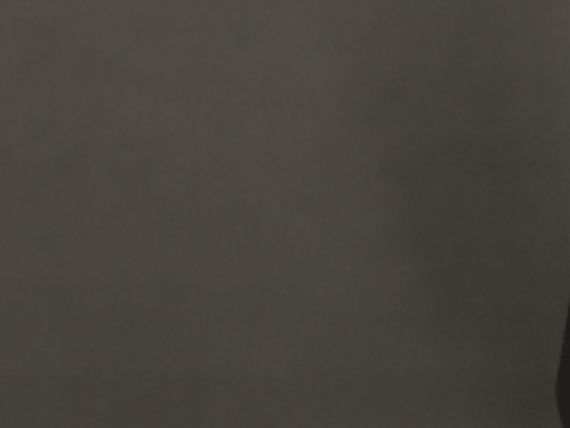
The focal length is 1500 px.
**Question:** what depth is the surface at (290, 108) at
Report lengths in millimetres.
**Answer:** approximately 187 millimetres

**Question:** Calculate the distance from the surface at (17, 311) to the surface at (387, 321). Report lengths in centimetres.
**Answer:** approximately 4.4 centimetres

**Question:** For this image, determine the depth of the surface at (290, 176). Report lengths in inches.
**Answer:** approximately 7.3 inches

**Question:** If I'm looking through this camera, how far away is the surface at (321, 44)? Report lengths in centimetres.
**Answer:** approximately 18.9 centimetres

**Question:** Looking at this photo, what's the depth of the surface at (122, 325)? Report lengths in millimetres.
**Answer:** approximately 179 millimetres

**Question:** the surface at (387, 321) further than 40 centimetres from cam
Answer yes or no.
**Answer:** no

